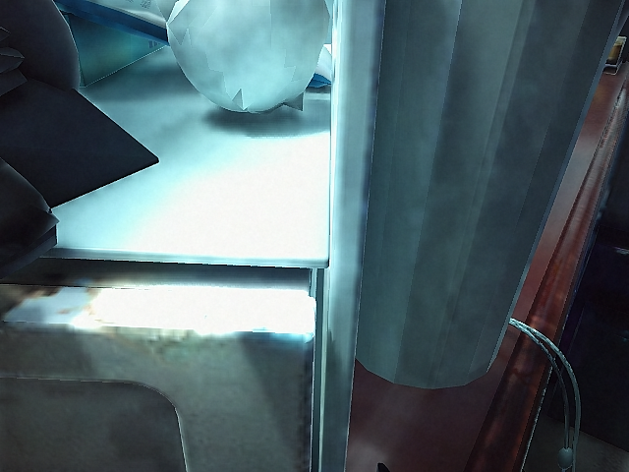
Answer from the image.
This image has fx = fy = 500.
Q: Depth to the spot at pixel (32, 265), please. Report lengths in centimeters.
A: Depth: 7.8 cm.
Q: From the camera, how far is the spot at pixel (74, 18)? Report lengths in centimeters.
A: It's 14.5 cm away.
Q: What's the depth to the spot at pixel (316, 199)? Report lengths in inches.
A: Approximately 3.4 in.
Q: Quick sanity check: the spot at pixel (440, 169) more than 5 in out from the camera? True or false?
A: false
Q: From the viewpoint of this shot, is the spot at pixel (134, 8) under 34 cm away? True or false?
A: true
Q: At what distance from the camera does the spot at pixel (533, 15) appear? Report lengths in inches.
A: About 2.6 in.
